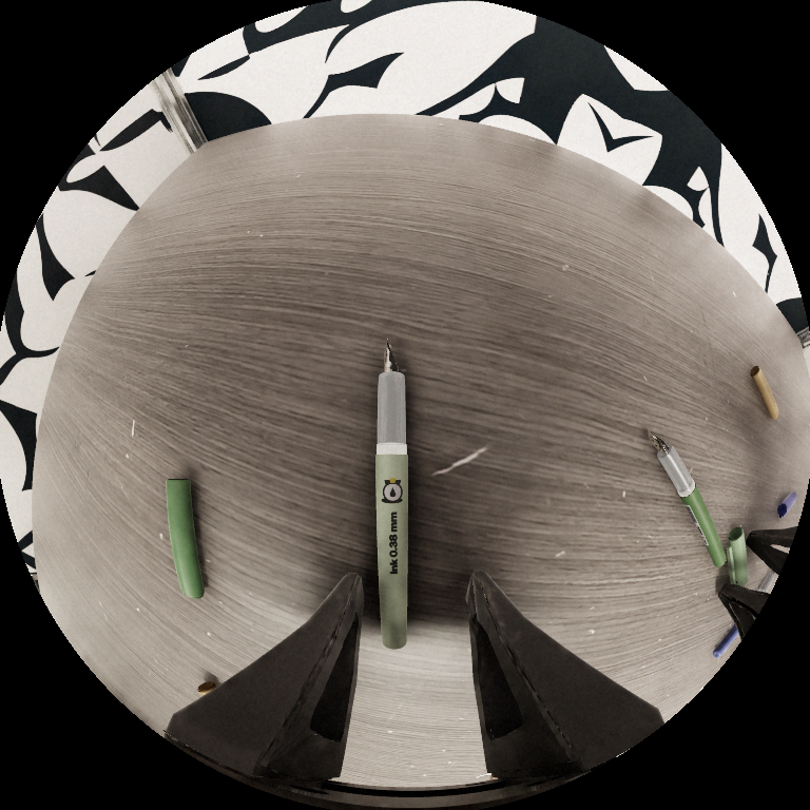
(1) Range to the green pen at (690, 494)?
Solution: 8.8 cm
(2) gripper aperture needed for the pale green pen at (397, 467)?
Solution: 1.1 cm
